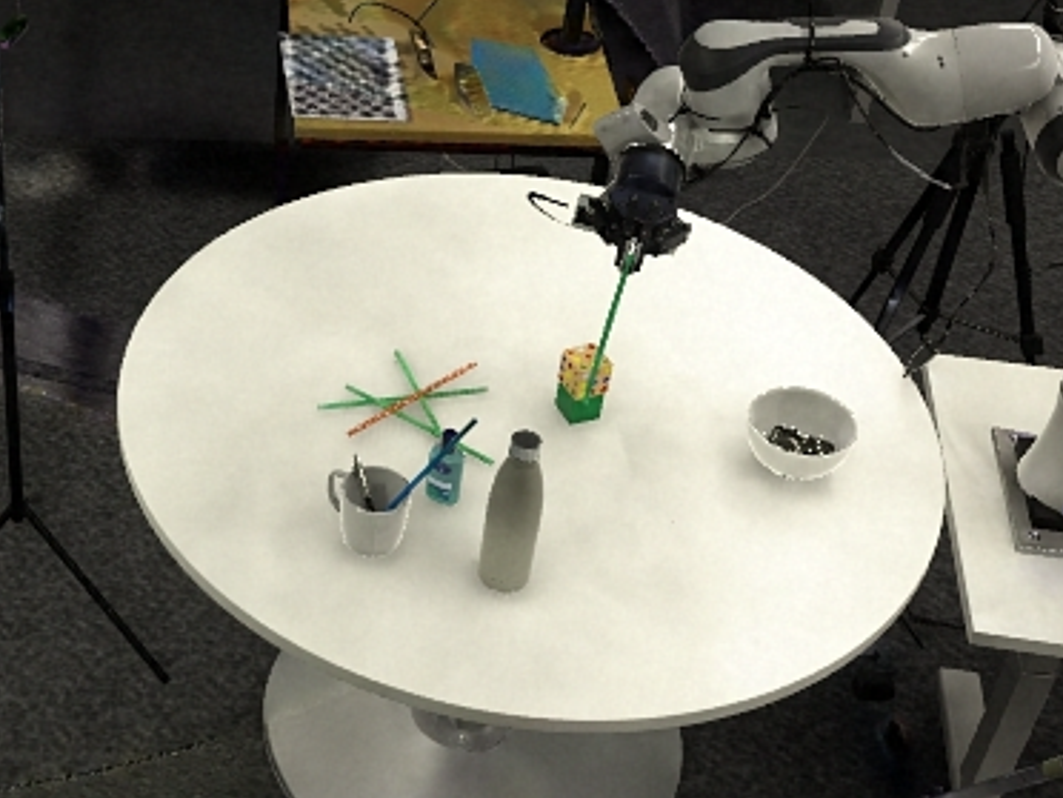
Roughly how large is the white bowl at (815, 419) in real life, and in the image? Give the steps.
True size ~ 16.2 cm
Edges: (745, 433), (857, 433)
Size in the image = 857 - 745 = 112 px
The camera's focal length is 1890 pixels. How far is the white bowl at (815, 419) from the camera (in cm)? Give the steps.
Distance from the camera = focal length * true size / size in the image = 1890 * 16.2 / 112 = 273.4 cm
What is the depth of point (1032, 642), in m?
2.460
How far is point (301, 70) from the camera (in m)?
3.484
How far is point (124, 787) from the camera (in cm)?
312.1
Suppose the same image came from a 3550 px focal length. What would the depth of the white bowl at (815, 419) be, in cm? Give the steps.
Distance from the camera = focal length * true size / size in the image = 3550 * 16.2 / 112 = 513.5 cm
